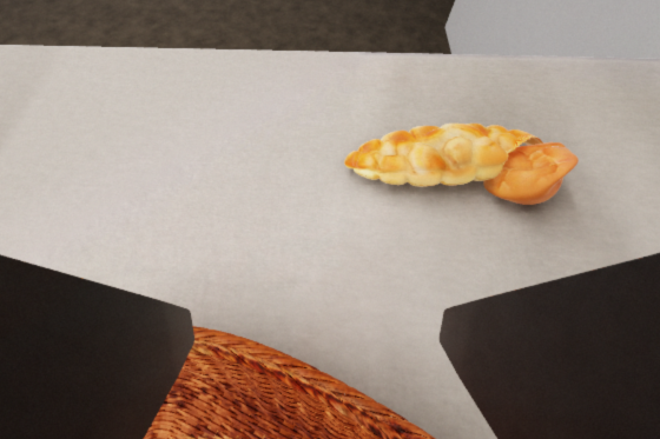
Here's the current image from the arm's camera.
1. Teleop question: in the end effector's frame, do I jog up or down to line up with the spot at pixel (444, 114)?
up
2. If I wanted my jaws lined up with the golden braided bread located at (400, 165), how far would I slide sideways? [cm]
right by 8.5
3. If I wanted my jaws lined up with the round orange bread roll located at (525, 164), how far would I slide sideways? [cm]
right by 20.6
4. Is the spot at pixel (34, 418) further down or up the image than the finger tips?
down
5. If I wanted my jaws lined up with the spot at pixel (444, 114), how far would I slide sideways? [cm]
right by 16.0
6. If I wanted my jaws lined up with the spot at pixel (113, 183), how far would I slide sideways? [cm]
left by 20.6
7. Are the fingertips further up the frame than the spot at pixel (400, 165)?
no
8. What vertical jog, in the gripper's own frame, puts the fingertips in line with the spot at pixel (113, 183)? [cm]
down by 1.6
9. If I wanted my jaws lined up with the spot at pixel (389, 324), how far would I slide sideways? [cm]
right by 6.6
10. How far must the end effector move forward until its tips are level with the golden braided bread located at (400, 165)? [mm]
227
